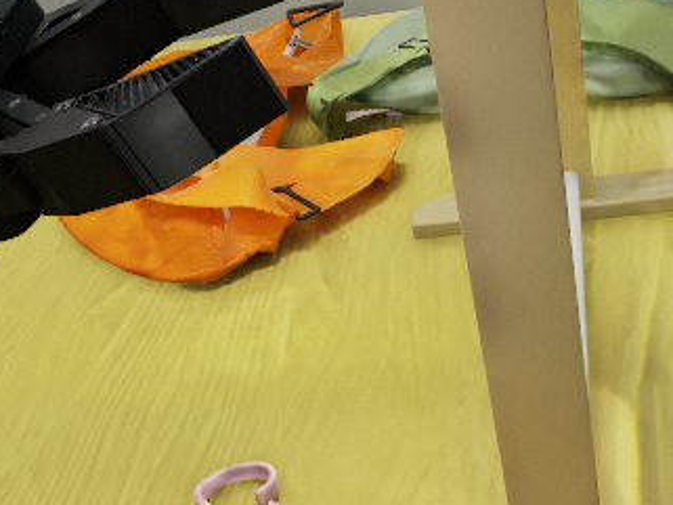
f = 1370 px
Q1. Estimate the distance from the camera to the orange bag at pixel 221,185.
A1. Somewhere near 920 mm.

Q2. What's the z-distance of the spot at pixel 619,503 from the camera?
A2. The depth is 695 mm.

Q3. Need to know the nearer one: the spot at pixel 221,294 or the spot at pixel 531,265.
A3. Pretty sure it's the spot at pixel 531,265.

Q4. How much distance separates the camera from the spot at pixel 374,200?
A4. Around 954 mm.

